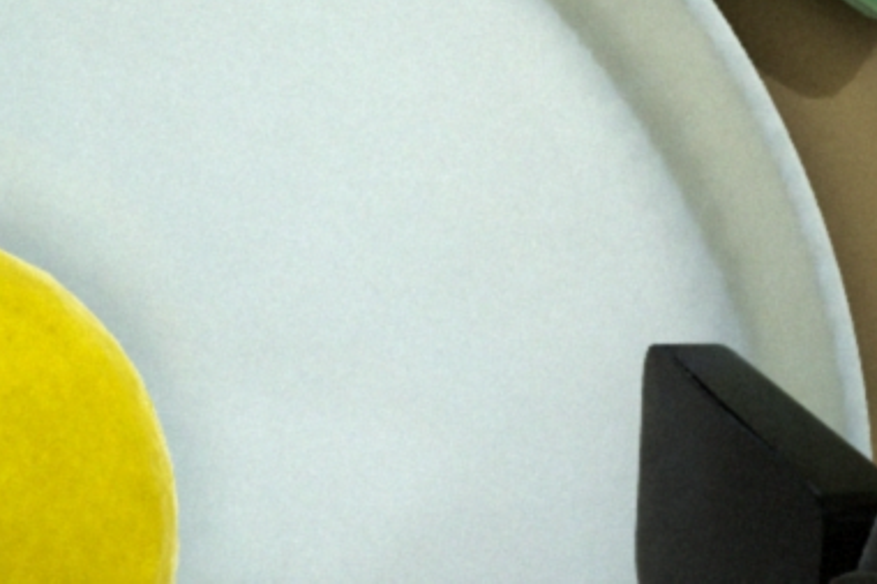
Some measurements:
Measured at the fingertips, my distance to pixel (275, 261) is 8.1 cm.
